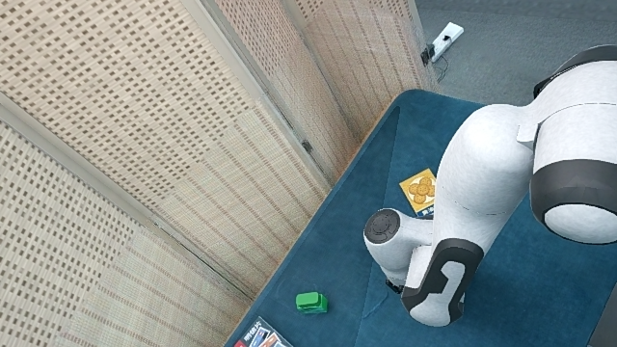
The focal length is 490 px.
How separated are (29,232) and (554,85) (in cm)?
102.7

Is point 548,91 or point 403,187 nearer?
point 548,91

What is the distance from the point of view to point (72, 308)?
3.603 feet

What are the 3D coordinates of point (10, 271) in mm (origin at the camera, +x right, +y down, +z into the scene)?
(-604, 198, 984)

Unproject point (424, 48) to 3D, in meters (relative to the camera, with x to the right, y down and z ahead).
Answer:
(0.499, -0.536, 2.085)

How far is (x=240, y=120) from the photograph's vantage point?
4.047 ft

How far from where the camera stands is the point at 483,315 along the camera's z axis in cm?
102.2

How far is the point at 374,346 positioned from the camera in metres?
1.079

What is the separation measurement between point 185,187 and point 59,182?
317 mm

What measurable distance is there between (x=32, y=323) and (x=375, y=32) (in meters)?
1.475

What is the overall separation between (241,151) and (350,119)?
0.776m

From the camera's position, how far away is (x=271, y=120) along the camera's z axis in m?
1.258

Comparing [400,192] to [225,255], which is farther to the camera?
[225,255]

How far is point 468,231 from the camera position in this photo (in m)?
0.624

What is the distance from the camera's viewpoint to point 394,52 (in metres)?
1.986

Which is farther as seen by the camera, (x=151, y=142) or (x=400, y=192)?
(x=400, y=192)

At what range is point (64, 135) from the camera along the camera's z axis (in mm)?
1118
